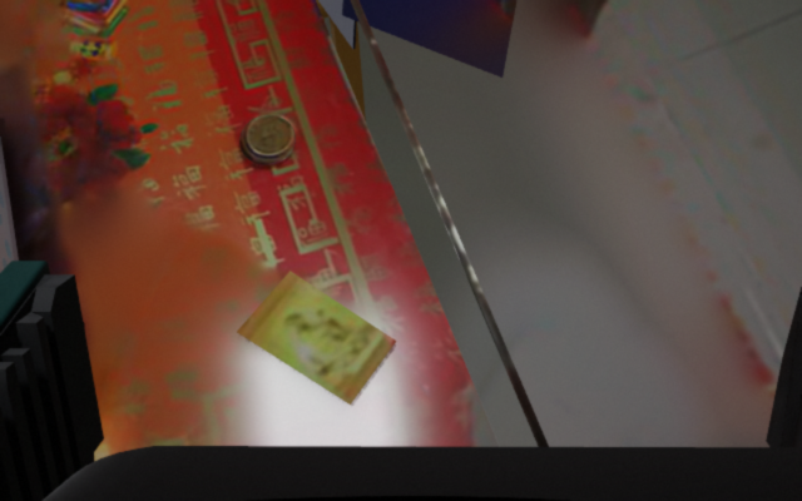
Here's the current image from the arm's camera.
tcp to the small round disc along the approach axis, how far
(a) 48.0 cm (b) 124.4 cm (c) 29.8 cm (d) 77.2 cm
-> c
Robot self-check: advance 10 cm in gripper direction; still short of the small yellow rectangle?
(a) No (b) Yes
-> b
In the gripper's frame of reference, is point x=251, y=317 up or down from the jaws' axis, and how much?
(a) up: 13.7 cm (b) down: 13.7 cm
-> b
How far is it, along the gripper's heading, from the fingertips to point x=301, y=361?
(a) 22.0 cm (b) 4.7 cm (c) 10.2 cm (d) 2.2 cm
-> a
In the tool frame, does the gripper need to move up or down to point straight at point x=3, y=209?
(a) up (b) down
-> b
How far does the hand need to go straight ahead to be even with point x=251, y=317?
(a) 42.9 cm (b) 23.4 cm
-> b
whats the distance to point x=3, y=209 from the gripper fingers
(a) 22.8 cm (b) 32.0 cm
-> b
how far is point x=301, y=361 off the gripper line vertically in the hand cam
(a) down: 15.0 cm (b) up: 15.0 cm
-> a
